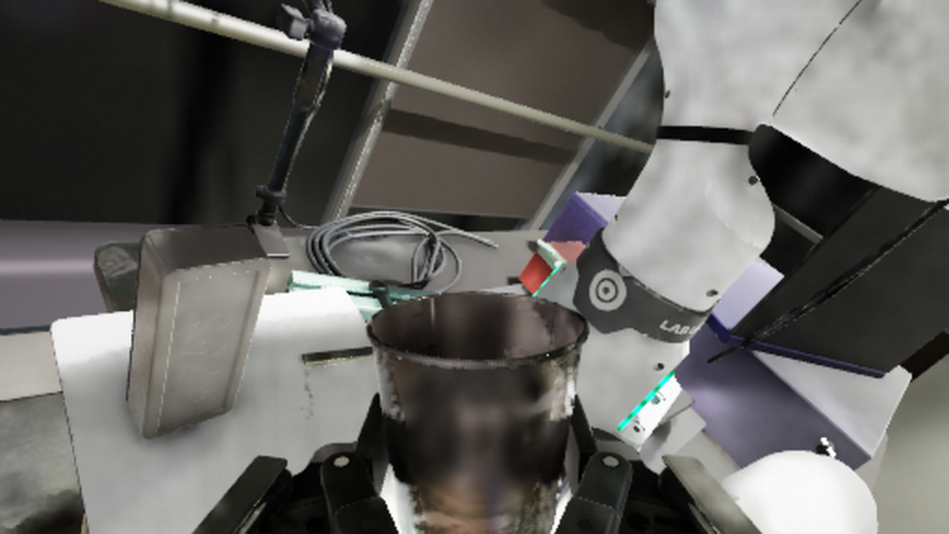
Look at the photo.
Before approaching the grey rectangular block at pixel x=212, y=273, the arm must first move 119 mm left and 39 mm up.
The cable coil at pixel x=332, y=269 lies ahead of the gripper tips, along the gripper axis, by 349 mm.
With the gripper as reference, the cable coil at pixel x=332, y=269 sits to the left.
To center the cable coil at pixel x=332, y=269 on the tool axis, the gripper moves 151 mm left and 47 mm down.
